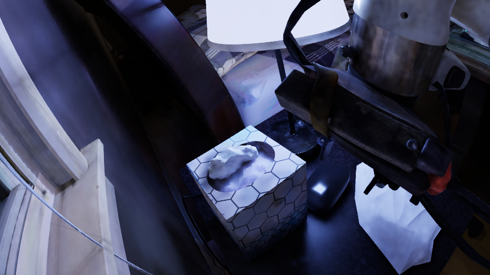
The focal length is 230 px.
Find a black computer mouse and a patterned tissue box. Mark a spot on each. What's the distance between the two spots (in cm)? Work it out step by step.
Black computer mouse: at (337, 178), depth: about 31.4 cm
Patterned tissue box: at (246, 205), depth: about 22.6 cm
Offset in the image plane: about 15.4 cm
Depth offset = 31.4 - 22.6 = 8.8 cm
Distance = sqrt(offset in the image plane^2 + depth offset^2) = sqrt(15.4^2 + 8.8^2) = 17.7 cm
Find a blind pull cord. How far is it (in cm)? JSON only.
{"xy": [24, 184], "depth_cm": 10.9}
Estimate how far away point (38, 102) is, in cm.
20.8
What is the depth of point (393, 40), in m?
0.118
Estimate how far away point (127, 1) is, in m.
0.418
